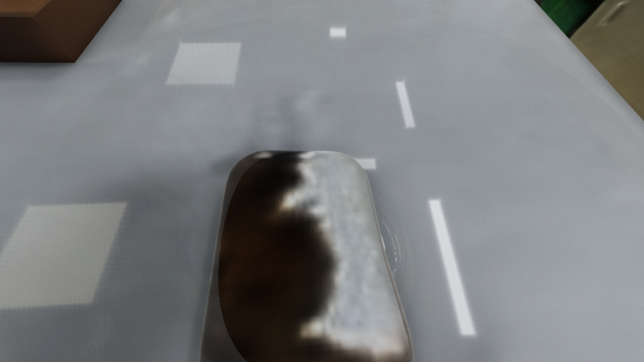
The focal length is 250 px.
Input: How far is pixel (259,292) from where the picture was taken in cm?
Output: Measured from the camera, pixel (259,292) is 6.6cm away.
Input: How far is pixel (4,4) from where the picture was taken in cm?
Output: Measured from the camera, pixel (4,4) is 13.1cm away.
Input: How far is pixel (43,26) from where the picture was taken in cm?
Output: Measured from the camera, pixel (43,26) is 13.1cm away.
